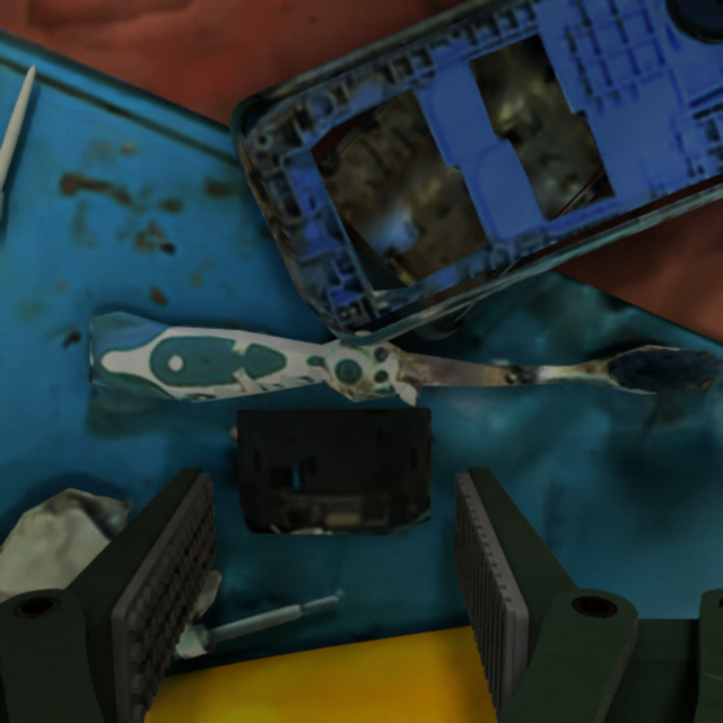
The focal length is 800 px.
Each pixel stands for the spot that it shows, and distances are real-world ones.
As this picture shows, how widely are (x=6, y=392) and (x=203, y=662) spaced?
0.282 feet

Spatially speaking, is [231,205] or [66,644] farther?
[231,205]

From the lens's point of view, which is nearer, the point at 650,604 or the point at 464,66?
the point at 464,66

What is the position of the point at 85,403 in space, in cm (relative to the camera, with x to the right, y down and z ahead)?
(-6.8, 1.0, 19.7)

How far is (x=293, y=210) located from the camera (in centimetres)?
17.6

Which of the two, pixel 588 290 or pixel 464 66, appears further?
pixel 588 290

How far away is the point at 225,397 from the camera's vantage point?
0.632ft

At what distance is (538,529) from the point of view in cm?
20.4

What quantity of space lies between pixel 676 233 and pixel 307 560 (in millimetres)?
122

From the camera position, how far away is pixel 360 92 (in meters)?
0.172

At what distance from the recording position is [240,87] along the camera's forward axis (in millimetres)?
185

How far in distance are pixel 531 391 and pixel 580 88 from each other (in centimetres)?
7.1

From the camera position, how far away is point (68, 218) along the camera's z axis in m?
0.190

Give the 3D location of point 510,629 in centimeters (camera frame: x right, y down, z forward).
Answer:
(2.2, 4.0, 11.8)

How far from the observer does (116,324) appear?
18.6 centimetres

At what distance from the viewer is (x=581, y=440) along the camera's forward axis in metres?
0.200

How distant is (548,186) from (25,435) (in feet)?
0.461
